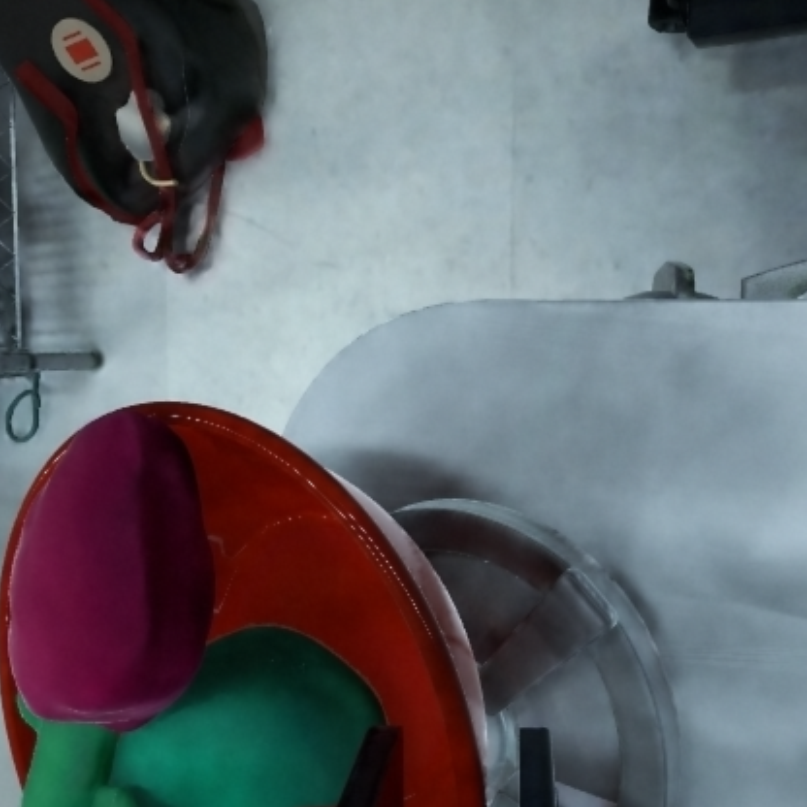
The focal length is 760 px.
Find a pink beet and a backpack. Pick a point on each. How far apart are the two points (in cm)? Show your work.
Pink beet: at (105, 631), depth ~ 15.4 cm
Backpack: at (160, 55), depth ~ 79.2 cm
Offset in the image plane ~ 51.4 cm
Depth offset = 79.2 - 15.4 = 63.8 cm
Distance = sqrt(offset in the image plane**2 + depth offset**2) = sqrt(51.4**2 + 63.8**2) = 81.9 cm
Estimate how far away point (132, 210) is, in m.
0.89
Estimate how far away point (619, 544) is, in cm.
20.6
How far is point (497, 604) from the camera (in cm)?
21.8
